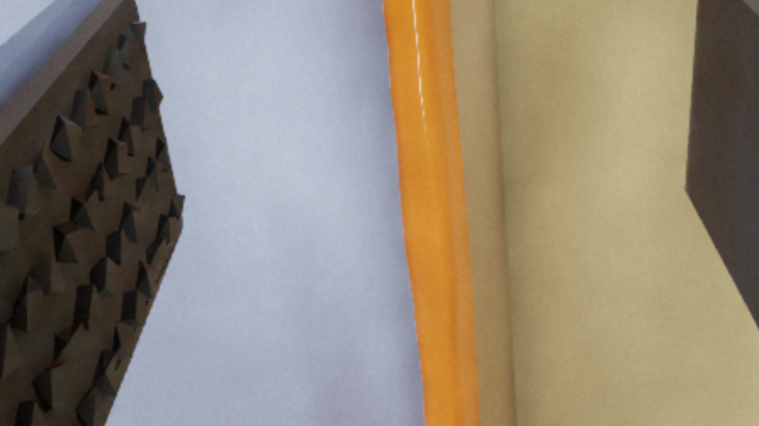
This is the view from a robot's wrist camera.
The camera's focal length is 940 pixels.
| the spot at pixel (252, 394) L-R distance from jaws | 3.0 centimeters to the left |
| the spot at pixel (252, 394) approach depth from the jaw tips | 4.1 centimeters |
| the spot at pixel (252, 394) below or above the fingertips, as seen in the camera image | below |
